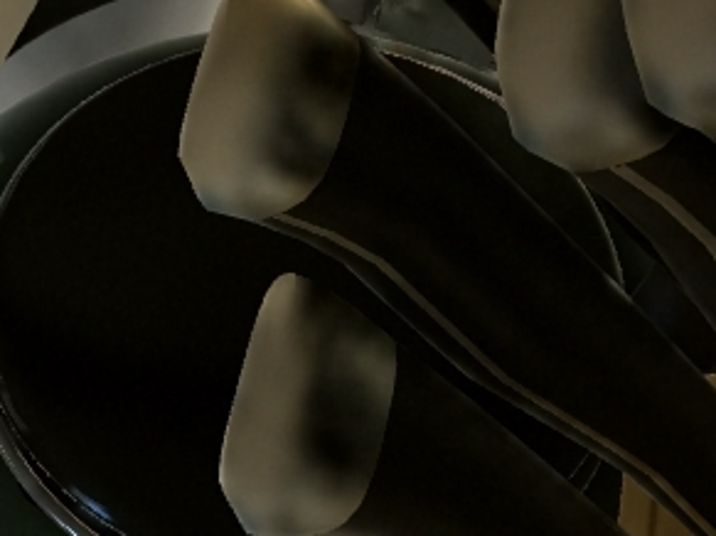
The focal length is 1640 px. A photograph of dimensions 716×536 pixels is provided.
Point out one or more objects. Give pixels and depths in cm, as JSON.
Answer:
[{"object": "knife", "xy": [323, 414], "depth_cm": 17.1}]

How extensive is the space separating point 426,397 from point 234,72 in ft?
0.14

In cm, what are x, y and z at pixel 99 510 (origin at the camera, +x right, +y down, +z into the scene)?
(-4.7, 4.4, 29.7)

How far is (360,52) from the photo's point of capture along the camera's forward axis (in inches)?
7.07

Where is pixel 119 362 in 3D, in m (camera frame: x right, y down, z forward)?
(-0.046, 0.018, 0.311)

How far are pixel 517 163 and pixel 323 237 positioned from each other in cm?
17.5

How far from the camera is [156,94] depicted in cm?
35.1

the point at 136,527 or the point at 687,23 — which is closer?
the point at 687,23

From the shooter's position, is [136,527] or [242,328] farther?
[242,328]

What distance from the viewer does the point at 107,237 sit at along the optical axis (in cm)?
32.7

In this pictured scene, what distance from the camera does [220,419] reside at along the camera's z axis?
307 mm

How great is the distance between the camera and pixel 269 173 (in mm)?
165

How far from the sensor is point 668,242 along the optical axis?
0.479 feet

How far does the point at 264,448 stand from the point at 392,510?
0.02 meters

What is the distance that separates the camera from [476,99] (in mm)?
358

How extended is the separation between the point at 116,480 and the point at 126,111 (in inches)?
3.44

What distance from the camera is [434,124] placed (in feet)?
0.61
